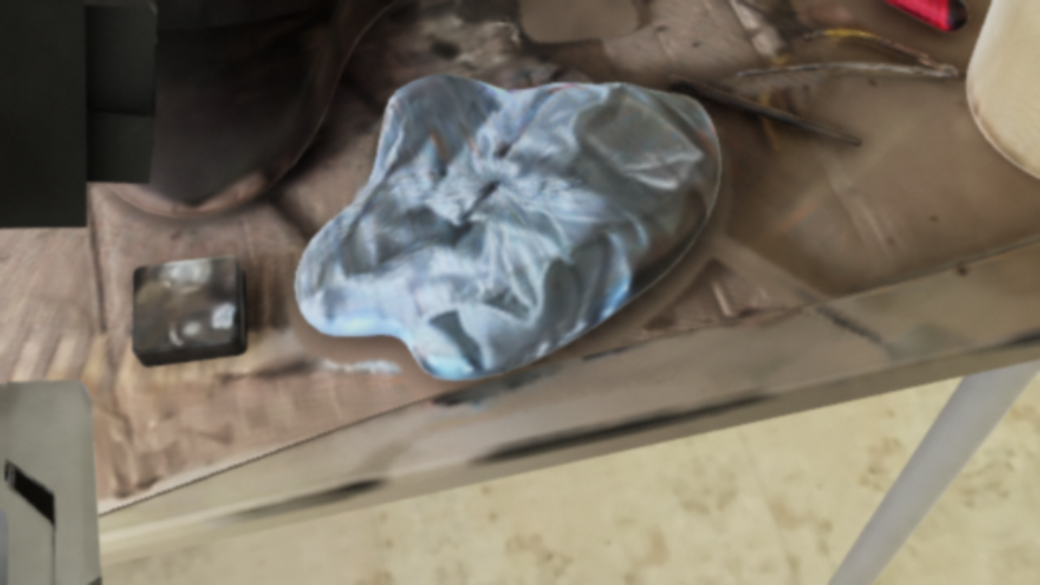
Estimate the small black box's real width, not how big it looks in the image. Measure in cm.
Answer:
I'd say 4.9 centimetres.
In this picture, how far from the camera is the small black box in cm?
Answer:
I'd estimate 48.9 centimetres.
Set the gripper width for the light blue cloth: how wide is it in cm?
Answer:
Around 16.4 centimetres, I'd say.
